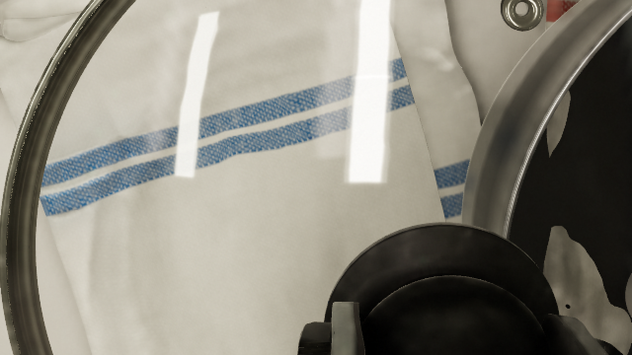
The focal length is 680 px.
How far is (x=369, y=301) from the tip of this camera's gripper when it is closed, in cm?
2.0

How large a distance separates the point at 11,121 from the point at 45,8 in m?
0.06

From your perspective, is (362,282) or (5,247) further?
(5,247)

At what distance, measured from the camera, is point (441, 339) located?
0.475 ft

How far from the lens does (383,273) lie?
0.545ft

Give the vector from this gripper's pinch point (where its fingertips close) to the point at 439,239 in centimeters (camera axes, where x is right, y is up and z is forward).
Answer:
(-0.1, 2.5, 0.0)

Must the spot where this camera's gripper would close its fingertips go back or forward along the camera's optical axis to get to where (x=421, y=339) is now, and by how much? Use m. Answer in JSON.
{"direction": "back", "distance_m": 0.019}

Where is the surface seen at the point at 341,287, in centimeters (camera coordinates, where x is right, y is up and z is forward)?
(0.6, -2.7, 17.0)

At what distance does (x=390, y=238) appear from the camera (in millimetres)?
167

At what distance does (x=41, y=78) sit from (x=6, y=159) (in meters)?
0.18

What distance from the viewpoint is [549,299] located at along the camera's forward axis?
6.62 inches

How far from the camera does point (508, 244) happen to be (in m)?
0.17

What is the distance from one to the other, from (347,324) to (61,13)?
9.55 inches

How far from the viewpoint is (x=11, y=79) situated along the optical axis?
1.053 feet

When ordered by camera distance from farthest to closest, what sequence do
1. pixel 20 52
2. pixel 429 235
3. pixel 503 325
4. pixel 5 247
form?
pixel 20 52 > pixel 5 247 > pixel 429 235 > pixel 503 325

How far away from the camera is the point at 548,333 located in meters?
0.16

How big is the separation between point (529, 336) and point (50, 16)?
0.27 metres

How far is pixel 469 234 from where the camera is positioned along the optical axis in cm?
16.5

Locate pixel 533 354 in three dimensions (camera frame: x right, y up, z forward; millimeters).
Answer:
(47, -38, 147)

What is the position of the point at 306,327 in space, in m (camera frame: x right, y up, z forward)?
(-0.002, -0.033, 0.150)

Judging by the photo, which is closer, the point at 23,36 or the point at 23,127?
the point at 23,127

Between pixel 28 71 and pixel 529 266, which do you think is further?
pixel 28 71

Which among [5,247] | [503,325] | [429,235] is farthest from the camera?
[5,247]

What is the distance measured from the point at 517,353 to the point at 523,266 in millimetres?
27

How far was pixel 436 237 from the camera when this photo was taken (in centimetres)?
16.5

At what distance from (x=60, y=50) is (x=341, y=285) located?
95mm

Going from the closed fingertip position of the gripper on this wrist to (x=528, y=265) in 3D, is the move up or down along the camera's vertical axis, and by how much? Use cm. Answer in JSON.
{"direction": "up", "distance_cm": 1.8}
